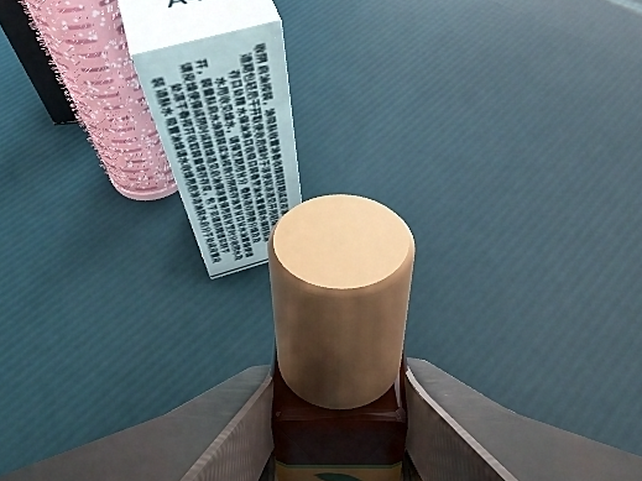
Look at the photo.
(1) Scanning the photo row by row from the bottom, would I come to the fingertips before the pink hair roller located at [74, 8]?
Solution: Yes.
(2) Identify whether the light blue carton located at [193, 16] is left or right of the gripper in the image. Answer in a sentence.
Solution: I'm going with left.
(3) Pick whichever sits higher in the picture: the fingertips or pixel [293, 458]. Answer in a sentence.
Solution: The fingertips are higher in the picture.
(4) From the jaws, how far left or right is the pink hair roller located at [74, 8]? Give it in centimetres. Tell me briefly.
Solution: 4.9 centimetres left, roughly.
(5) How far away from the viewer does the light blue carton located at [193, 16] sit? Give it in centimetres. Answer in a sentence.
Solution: It's 9.7 centimetres away.
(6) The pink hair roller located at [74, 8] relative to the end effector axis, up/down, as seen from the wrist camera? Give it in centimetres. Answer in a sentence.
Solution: You need 6.1 centimetres up.
